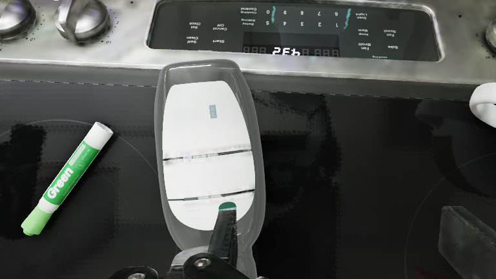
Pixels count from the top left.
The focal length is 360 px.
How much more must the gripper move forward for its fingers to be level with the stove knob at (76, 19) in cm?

approx. 19.9cm

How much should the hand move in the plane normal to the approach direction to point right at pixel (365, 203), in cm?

right by 6.6cm and down by 6.5cm

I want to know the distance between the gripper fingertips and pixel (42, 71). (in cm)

approx. 31.4cm

